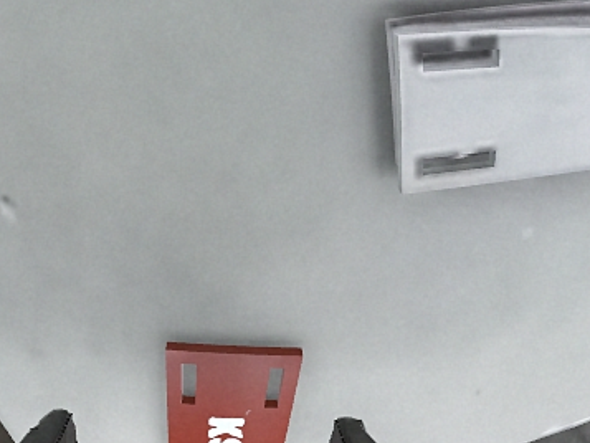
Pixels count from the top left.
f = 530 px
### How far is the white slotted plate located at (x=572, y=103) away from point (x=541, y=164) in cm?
Approximately 1.2 centimetres.

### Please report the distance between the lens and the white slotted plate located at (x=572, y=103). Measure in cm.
Approximately 8.2 centimetres.

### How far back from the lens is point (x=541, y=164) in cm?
Approximately 8.7 centimetres.

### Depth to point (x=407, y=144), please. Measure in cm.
Approximately 8.3 centimetres.

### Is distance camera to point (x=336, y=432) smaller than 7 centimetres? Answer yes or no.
No.

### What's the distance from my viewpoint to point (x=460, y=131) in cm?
Approximately 8.2 centimetres.

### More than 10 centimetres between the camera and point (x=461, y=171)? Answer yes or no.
No.

